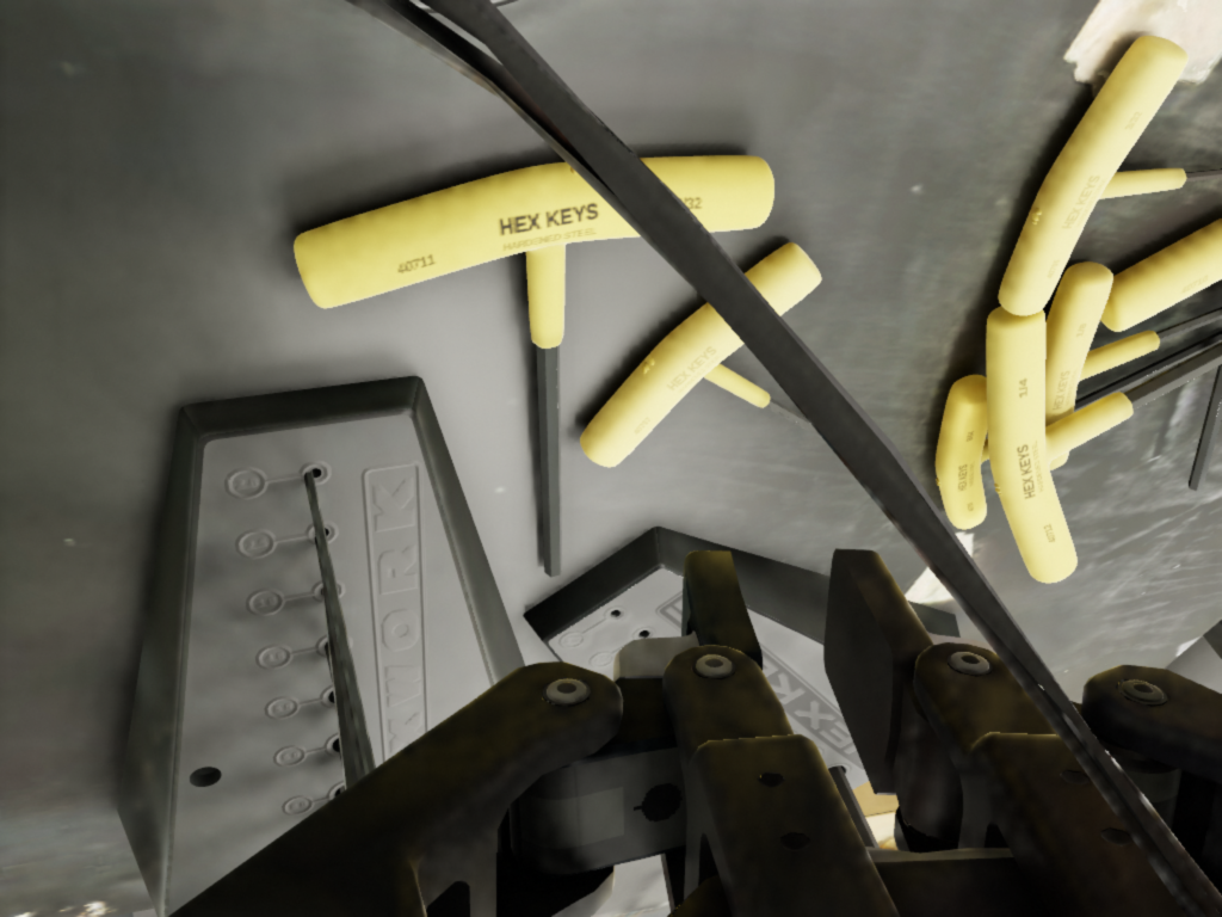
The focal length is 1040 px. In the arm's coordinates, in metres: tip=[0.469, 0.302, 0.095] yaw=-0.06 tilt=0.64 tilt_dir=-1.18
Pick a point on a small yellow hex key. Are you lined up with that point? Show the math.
Small yellow hex key: pixel (704, 330)
Spot straight below the gripper: (578, 219)
Gap right in the image ≈ 0.030 m
Gap up in the image ≈ -0.032 m
Image right, in the arm's axes = (cos(yaw), sin(yaw)) = (cos(-0.06), sin(-0.06)) = (0.998, -0.060)
Image up, in the arm's axes = (-sin(yaw), cos(yaw)) = (0.060, 0.998)
Move = gap right × image right + gap up × image up = 0.030 × (0.998, -0.060) + (-0.032) × (0.060, 0.998) = (0.028, -0.034) m
New position = tip + move = (0.469, 0.302) + (0.028, -0.034) = (0.497, 0.268) m
Distance to move = √(0.028² + (-0.034)²) = 0.044 m
Lined up (within 0.02 m)? 0.044 ≥ 0.02, so no
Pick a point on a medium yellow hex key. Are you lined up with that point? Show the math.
Medium yellow hex key: pixel (1048, 551)
Spot straight below the gripper: (578, 219)
Gap right in the image ≈ 0.149 m
Gap up in the image ≈ -0.130 m
Image right, in the arm's axes = (cos(yaw), sin(yaw)) = (cos(-0.06), sin(-0.06)) = (0.998, -0.060)
Image up, in the arm's axes = (-sin(yaw), cos(yaw)) = (0.060, 0.998)
Move = gap right × image right + gap up × image up = 0.149 × (0.998, -0.060) + (-0.130) × (0.060, 0.998) = (0.141, -0.139) m
New position = tip + move = (0.469, 0.302) + (0.141, -0.139) = (0.610, 0.163) m
Distance to move = √(0.141² + (-0.139)²) = 0.198 m
Lined up (within 0.02 m)? 0.198 ≥ 0.02, so no
